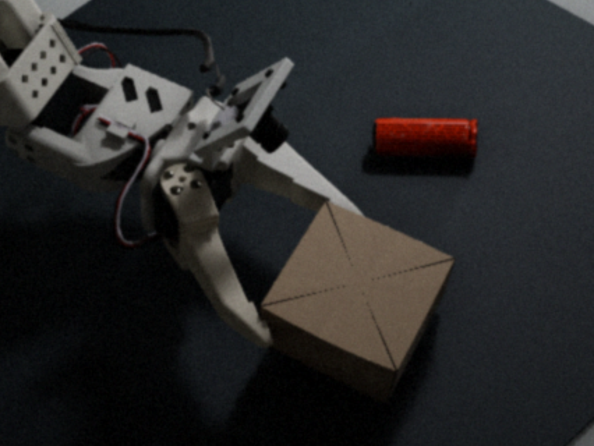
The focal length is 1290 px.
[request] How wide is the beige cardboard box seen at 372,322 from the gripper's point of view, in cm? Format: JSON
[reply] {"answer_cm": 6.7}
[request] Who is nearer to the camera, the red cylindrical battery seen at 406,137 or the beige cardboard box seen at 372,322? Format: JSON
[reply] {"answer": "beige cardboard box"}
